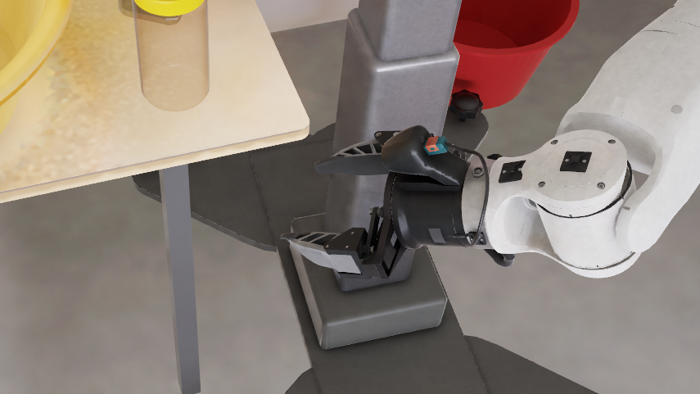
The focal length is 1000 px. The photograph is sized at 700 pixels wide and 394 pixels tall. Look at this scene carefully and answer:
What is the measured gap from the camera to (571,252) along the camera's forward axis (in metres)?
0.777

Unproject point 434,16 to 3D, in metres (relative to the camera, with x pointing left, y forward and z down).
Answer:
(-0.100, 1.194, -0.214)

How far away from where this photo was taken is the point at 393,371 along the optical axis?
1.610m

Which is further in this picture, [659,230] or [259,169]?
[259,169]

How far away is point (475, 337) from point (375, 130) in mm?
510

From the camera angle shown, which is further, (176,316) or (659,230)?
(176,316)

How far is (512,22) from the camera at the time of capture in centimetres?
220.8

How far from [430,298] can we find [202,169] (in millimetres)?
508

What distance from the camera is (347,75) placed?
1336 mm

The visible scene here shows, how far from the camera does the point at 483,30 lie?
2.236 m

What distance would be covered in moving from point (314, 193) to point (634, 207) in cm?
112.6

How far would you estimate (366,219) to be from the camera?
4.795 feet

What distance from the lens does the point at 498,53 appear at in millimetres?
1889

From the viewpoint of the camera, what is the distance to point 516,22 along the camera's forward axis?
2199 mm

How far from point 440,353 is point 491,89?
0.618 m

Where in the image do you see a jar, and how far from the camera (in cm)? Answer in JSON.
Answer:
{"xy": [183, 69], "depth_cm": 101.7}

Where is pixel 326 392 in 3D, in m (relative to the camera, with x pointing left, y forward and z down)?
(0.037, 1.576, 0.306)
